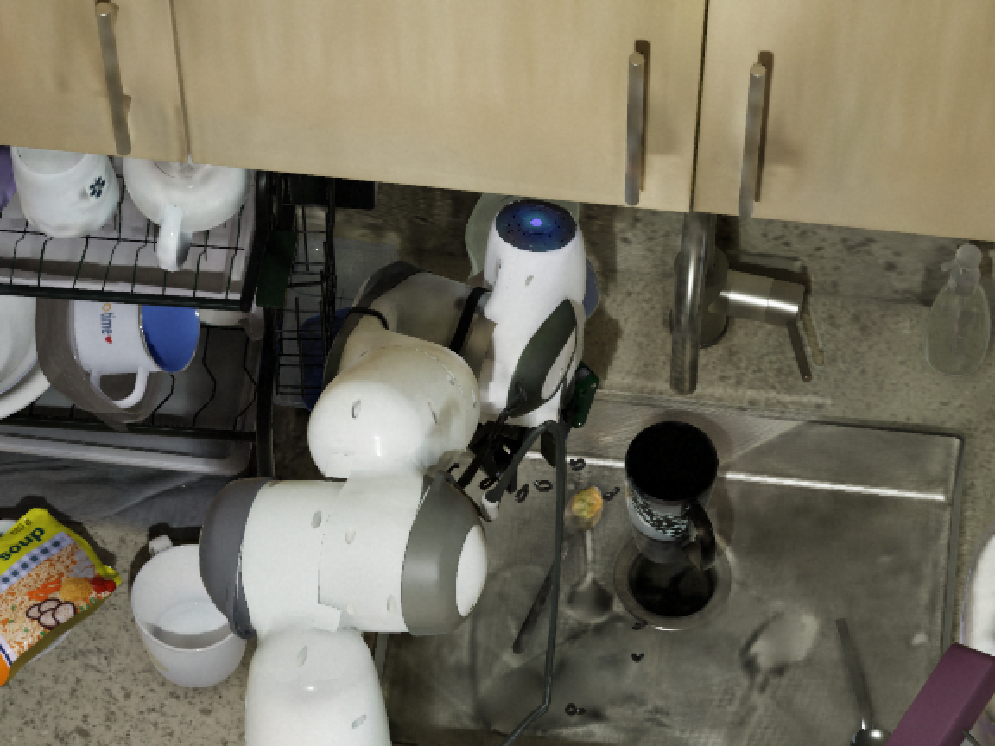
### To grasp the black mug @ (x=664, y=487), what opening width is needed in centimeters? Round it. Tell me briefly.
The physical width of the black mug @ (x=664, y=487) comes out to 8 centimeters.

